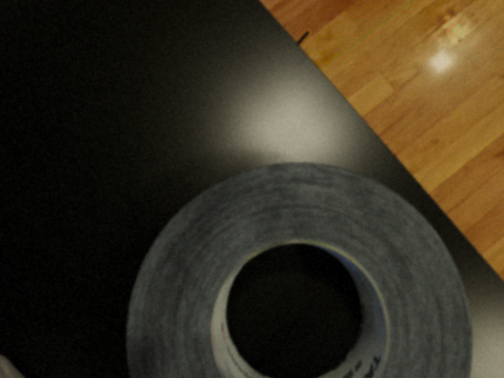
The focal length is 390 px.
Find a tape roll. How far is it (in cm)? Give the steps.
Location: (394, 251)
Opposite edges: (126, 341), (472, 341)
Size in the image = 472 − 126 = 346 px
Physical size ≈ 15.4 cm
Distance from the camera = focal length × physical size ÷ size in the image = 390 × 15.4 ÷ 346 = 17.4 cm
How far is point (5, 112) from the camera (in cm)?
23.5
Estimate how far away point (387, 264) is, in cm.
17.6
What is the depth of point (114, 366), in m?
0.22
